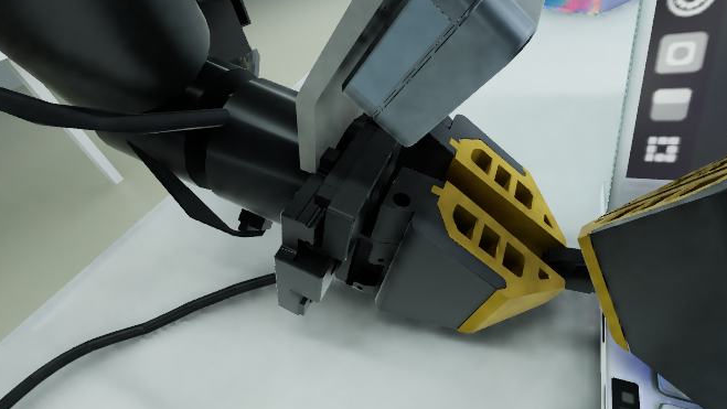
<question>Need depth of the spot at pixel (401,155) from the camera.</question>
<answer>0.147 metres</answer>
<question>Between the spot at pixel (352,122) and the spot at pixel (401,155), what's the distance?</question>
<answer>0.024 metres</answer>
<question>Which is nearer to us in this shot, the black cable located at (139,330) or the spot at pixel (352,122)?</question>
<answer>the spot at pixel (352,122)</answer>
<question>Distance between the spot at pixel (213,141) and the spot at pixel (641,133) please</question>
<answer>0.155 metres</answer>
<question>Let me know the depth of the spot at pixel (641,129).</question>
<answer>0.129 metres</answer>
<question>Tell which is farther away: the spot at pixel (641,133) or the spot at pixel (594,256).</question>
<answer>the spot at pixel (641,133)</answer>
